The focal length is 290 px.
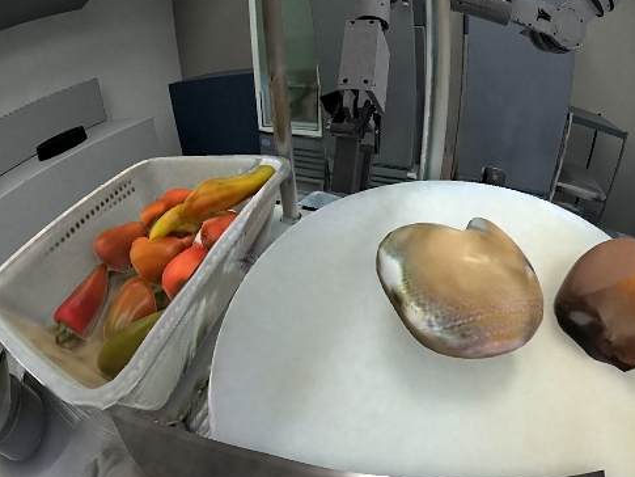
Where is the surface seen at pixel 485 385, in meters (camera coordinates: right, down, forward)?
(0.083, 0.074, 0.117)

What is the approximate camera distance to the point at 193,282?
0.626ft

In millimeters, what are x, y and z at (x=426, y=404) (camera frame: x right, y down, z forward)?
(50, 77, 115)

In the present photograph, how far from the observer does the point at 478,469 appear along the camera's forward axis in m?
0.084

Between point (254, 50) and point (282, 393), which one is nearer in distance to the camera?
point (282, 393)

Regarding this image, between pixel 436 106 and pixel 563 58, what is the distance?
1372 mm

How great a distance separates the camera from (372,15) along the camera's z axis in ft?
0.926

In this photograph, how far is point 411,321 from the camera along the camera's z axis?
0.403 ft

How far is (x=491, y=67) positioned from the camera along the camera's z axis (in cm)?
105.2

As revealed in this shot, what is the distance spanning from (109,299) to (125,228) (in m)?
0.097

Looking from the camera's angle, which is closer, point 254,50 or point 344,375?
point 344,375

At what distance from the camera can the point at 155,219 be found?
334mm

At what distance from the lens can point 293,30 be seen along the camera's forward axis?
1439 millimetres

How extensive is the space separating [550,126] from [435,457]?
159.9 centimetres

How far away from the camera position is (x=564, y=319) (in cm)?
12.7

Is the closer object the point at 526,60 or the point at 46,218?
the point at 526,60

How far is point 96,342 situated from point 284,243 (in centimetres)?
25.6

